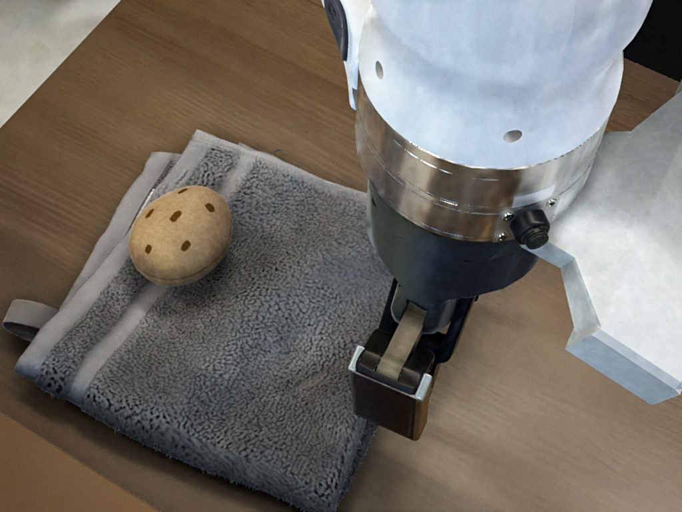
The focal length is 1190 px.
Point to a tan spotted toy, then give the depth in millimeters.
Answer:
(199, 219), 579 millimeters

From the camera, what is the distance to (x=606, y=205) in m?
0.423

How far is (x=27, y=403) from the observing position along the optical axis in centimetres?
59.0

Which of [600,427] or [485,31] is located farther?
[600,427]

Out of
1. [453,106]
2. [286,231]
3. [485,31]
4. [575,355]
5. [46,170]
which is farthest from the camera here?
[46,170]

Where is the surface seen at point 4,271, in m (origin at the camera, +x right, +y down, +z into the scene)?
(-0.177, 0.008, 0.628)

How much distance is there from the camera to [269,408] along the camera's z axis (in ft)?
1.866

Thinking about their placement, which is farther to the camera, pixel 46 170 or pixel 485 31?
pixel 46 170

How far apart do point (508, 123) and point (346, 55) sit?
101 mm

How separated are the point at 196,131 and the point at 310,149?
0.213ft

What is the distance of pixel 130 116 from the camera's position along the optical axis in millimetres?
682

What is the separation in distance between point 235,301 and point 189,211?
0.164 ft

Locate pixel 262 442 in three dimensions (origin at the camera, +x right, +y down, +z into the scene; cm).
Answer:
(-3.7, 8.7, 55.6)

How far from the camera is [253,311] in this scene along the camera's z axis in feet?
1.917

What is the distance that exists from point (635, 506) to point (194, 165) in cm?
28.6

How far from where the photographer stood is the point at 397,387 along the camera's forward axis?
0.469m

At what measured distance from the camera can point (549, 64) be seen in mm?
332

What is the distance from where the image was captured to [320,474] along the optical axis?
0.548 meters
